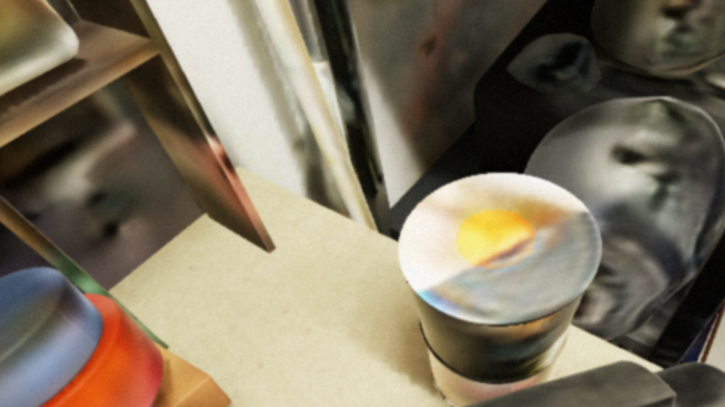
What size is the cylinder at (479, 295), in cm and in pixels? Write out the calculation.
Real size ~ 11.4 cm
Opposite edges: (448, 369), (530, 176)
Size in the image = sqrt((530 - 448)**2 + (369 - 176)**2) = 210 px
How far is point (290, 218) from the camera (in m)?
0.459
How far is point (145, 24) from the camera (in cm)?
27.1
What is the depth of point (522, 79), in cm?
75.1
